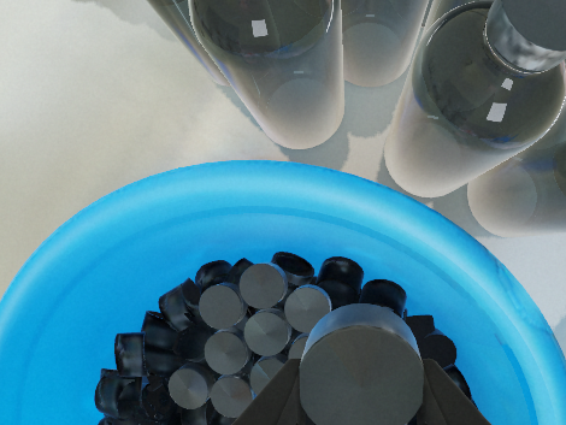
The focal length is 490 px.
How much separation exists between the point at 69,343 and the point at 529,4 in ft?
0.934

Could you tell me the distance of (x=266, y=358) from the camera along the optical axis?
0.289m

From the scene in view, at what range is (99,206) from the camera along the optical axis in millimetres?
218

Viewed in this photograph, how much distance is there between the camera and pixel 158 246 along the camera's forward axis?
0.259m

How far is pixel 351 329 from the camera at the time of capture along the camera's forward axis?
0.314ft

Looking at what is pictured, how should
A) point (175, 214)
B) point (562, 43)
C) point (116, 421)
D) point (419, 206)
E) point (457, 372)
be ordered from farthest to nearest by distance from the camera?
point (116, 421), point (457, 372), point (175, 214), point (419, 206), point (562, 43)

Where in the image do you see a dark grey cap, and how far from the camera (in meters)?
(358, 396), 0.097 meters

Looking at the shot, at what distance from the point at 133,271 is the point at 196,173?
92mm

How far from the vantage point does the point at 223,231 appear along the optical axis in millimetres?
267

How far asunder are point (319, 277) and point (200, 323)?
87mm

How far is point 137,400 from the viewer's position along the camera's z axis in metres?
0.303

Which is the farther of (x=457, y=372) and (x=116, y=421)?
(x=116, y=421)

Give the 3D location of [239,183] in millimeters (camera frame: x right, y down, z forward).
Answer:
(-19, -13, 212)

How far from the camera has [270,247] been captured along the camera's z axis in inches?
12.71

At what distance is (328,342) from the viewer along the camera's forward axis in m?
0.097

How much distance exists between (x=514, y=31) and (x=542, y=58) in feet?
0.040

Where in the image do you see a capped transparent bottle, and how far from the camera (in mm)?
(265, 60), 182 mm

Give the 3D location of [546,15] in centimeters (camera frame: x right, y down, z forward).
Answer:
(7.0, -5.7, 11.3)

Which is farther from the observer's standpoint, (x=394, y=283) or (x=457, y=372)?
(x=394, y=283)
